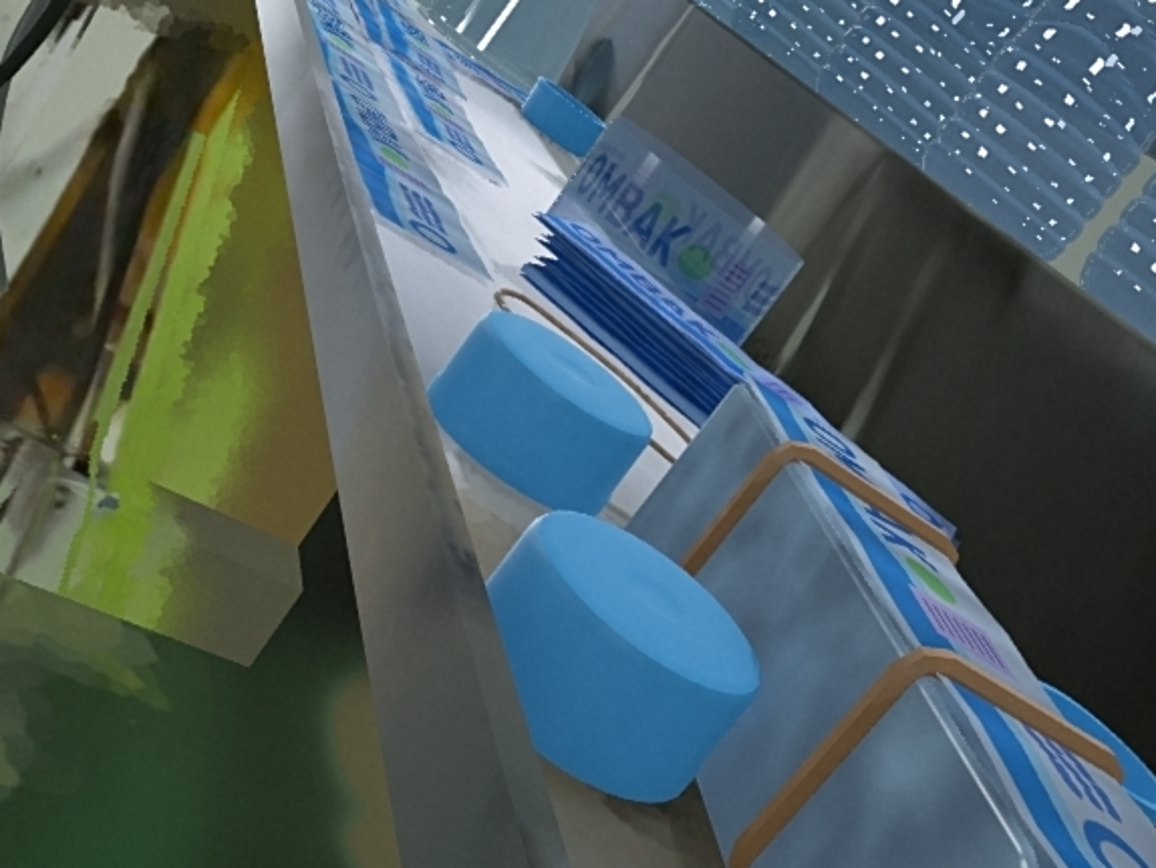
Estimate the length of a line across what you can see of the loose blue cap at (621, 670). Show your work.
Physical size ≈ 3.1 cm
Endpoints: (495, 572), (716, 743)
Size in pixels = √((716 - 495)² + (743 - 572)²) = 279 px
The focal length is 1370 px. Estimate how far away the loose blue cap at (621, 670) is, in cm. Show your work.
Depth = focal length × physical size / size in pixels = 1370 × 3.1 / 279 = 15.2 cm
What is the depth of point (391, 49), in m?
0.47
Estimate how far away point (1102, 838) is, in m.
0.13
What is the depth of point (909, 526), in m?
0.19
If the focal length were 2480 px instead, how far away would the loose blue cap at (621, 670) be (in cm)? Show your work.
Depth = focal length × physical size / size in pixels = 2480 × 3.1 / 279 = 27.6 cm
